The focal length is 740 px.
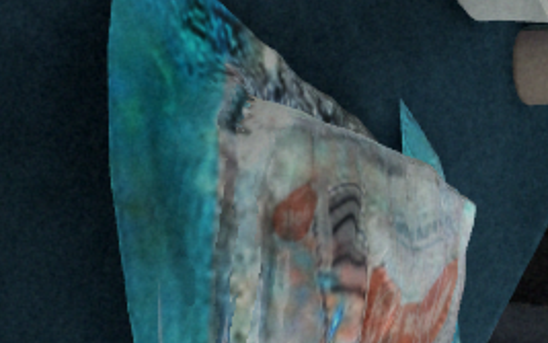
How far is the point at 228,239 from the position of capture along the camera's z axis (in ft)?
0.691

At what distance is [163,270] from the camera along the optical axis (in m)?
0.206

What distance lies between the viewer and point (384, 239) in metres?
0.250

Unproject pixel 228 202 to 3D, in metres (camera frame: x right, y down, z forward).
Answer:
(-0.013, 0.009, 0.210)

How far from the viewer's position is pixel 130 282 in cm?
19.8

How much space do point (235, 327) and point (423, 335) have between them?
4.32 inches

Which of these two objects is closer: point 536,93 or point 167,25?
point 167,25

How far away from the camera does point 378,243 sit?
249 mm

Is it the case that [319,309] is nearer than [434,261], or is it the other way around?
[319,309]

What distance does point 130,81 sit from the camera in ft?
0.664

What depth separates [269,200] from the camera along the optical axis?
0.214 metres

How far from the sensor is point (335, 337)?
23.9cm

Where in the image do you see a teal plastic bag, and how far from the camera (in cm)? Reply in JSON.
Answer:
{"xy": [354, 311], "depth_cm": 24.1}

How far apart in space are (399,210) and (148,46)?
110 mm

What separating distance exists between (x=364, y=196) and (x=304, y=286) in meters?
0.042

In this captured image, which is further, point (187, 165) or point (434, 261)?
point (434, 261)

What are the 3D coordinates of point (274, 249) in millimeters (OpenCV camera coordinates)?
(0, 23, 214)

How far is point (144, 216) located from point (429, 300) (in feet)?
0.448
